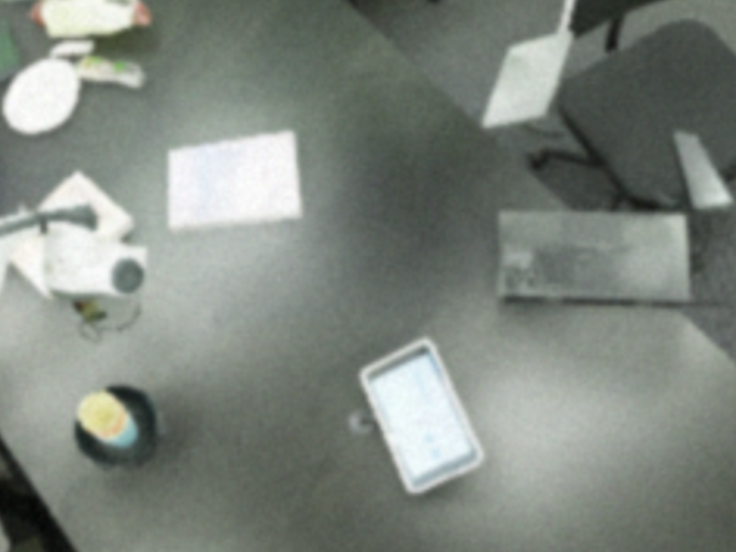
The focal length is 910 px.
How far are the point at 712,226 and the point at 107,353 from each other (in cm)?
180.3

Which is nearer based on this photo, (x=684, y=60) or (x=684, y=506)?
(x=684, y=506)

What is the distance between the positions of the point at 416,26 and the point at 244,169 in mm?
1308

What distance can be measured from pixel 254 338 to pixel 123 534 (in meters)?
0.480

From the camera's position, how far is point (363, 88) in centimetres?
215.2

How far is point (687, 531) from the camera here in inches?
66.65

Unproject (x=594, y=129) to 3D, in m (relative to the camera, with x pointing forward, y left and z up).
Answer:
(2.406, -0.563, 0.363)

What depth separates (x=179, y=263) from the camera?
198.2cm

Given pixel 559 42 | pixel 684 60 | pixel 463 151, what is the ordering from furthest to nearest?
1. pixel 684 60
2. pixel 559 42
3. pixel 463 151

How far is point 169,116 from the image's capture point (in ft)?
7.050

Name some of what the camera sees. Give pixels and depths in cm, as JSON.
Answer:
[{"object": "laptop", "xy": [650, 266], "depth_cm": 190.7}, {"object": "white tablet", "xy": [406, 378], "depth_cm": 177.9}]

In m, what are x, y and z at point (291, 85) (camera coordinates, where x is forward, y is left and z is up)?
(2.167, 0.181, 0.439)

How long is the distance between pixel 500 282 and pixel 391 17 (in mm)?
1544

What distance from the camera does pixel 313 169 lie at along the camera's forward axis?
2066mm

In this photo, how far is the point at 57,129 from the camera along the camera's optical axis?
2151 millimetres

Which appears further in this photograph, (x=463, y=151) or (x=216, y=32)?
(x=216, y=32)

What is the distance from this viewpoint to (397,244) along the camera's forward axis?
197.5 centimetres

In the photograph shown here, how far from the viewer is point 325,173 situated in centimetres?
206.1
